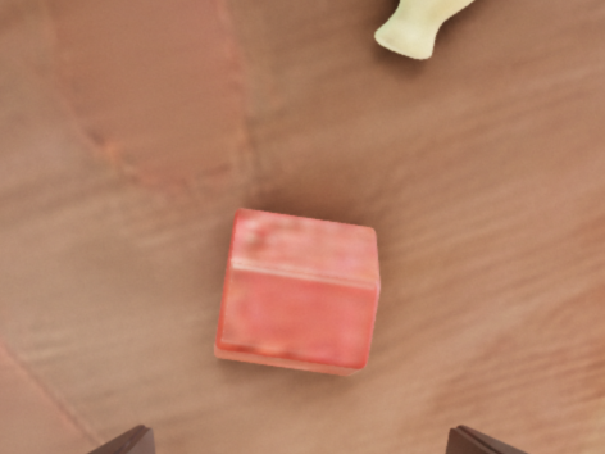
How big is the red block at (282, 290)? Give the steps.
Actual size ~ 3.8 cm
Opposite edges: (224, 282), (378, 305)
Size in pixels = sqrt((378 - 224)**2 + (305 - 282)**2) = 156 px
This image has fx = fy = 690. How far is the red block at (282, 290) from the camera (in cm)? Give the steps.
Depth = focal length * actual size / size in pixels = 690 * 3.8 / 156 = 16.8 cm
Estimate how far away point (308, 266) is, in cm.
17.2
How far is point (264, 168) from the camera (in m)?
0.20
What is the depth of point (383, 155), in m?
0.20
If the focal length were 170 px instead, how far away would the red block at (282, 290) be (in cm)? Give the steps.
Depth = focal length * actual size / size in pixels = 170 * 3.8 / 156 = 4.1 cm
